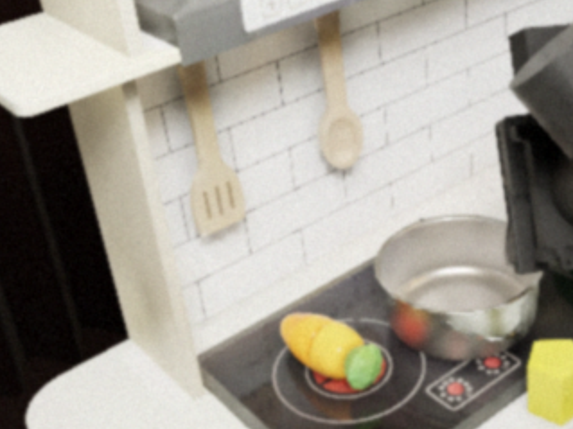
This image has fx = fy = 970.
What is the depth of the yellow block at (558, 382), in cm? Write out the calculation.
Actual size ~ 5.4 cm
Edge pixels: (558, 339), (558, 425)
Size in pixels = 425 - 339 = 86 px
Distance from the camera = focal length * actual size / size in pixels = 970 * 5.4 / 86 = 60.9 cm
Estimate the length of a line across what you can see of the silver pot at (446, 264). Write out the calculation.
Actual size ~ 10.8 cm
Edge pixels: (383, 288), (538, 288)
Size in pixels = 538 - 383 = 155 px
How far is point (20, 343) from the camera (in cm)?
155.2
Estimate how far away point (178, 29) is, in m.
0.53
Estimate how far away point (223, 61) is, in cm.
68.6
